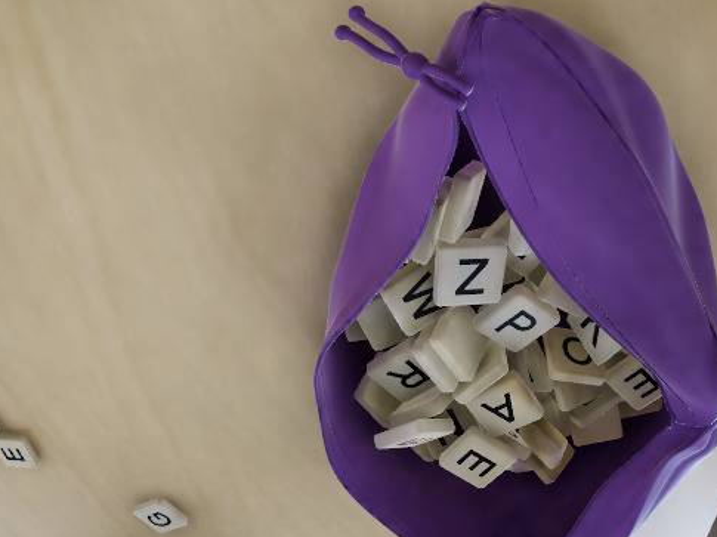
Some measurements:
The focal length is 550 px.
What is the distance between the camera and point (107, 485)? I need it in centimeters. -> 22.2 cm
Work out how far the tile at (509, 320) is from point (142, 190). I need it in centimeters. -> 11.3 cm
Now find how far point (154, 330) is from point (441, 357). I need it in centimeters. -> 9.6 cm
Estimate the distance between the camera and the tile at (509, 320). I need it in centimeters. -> 15.4 cm
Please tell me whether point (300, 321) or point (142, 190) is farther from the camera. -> Point (300, 321)
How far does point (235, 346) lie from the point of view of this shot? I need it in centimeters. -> 18.3 cm
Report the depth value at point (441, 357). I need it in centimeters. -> 15.7 cm
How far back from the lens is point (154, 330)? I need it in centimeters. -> 17.9 cm
